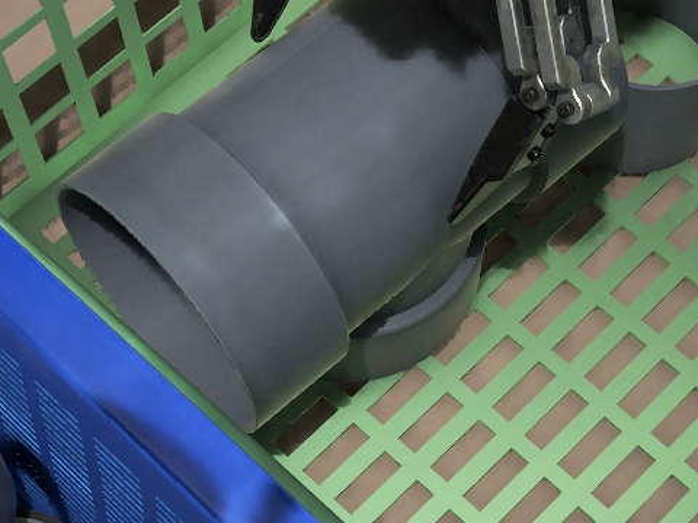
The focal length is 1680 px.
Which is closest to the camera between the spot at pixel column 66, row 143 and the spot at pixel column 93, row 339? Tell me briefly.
Looks like the spot at pixel column 93, row 339.
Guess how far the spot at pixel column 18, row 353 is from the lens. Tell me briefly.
I'd say 502 millimeters.
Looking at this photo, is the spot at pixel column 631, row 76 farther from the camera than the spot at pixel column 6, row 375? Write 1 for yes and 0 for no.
1
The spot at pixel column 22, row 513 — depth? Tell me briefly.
It's 543 millimeters away.
